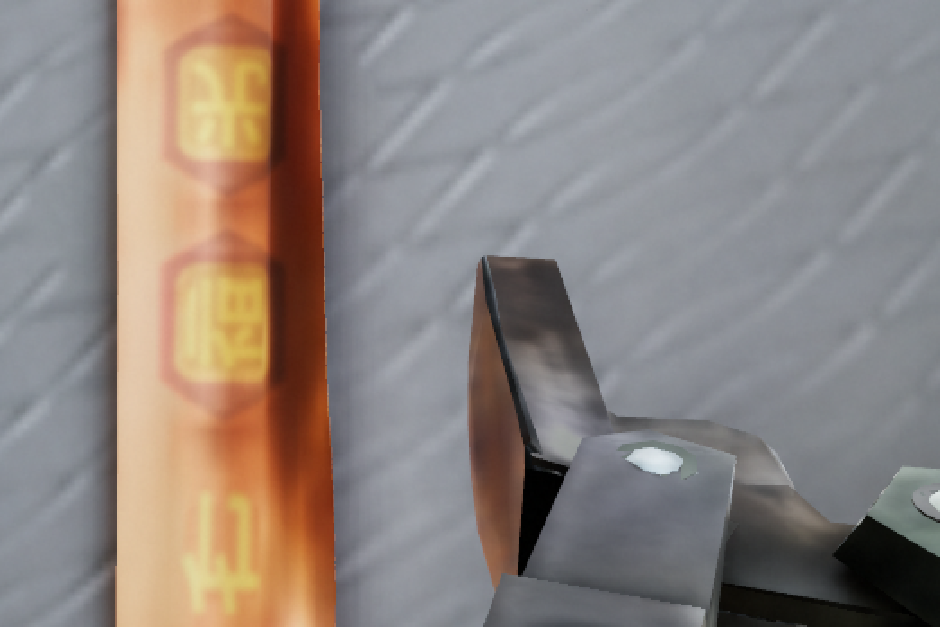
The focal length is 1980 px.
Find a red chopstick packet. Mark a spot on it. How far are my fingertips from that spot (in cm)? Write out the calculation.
Where the fingertips would meet: at (221, 337), depth ~ 18.0 cm
Red chopstick packet: at (243, 574), depth ~ 22.7 cm
Forward = object depth - fingertip depth = 22.7 - 18.0 = 4.7 cm
Right of the fingertips ~ 0.1 cm
Down from the fingertips ~ 3.1 cm
Total distance = sqrt(forward**2 + right**2 + down**2) = sqrt(4.7**2 + 0.1**2 + 3.1**2) = 5.6 cm
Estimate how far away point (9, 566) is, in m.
0.233
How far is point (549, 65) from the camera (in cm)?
24.4
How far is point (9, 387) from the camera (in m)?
0.236
